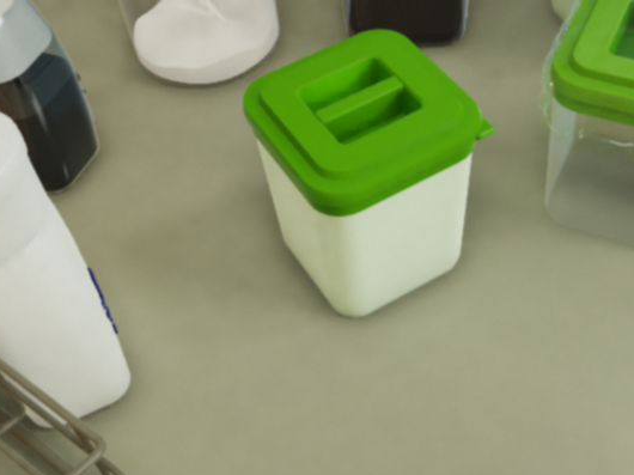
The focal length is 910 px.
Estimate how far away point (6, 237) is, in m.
0.281
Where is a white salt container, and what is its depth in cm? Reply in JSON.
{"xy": [376, 261], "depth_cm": 34.7}
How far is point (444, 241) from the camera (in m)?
0.363
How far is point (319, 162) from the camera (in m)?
0.311
